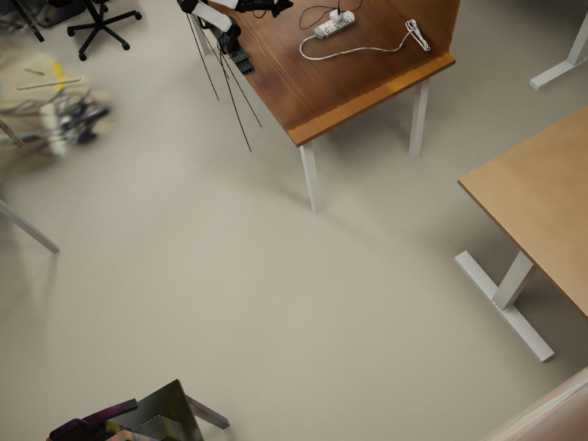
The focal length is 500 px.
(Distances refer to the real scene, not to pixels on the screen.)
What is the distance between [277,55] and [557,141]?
126.1cm

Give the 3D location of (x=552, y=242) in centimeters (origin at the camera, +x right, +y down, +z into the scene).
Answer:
(89.3, 7.5, 171.2)

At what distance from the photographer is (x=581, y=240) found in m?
1.702

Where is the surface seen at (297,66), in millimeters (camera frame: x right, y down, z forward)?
(16, -703, 2272)

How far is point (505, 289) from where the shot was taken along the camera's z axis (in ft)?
7.048

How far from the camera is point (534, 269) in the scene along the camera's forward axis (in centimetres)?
193.0

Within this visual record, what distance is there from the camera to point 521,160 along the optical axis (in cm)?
189.0

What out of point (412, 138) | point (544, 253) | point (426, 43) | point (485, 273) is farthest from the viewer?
point (412, 138)

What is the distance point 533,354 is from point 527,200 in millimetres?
821

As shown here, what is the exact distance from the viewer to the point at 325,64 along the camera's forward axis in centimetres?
225.4

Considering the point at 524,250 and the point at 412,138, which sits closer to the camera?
the point at 524,250

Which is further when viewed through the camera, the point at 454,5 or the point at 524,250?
the point at 454,5

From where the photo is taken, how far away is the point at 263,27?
95.91 inches

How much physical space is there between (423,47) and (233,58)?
86.3 cm

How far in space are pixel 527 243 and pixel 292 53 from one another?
1326 mm

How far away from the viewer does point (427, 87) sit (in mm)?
2345

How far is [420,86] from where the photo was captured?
7.632 ft

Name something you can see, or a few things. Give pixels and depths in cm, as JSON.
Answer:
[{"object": "white power strip", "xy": [322, 30], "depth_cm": 233.1}]
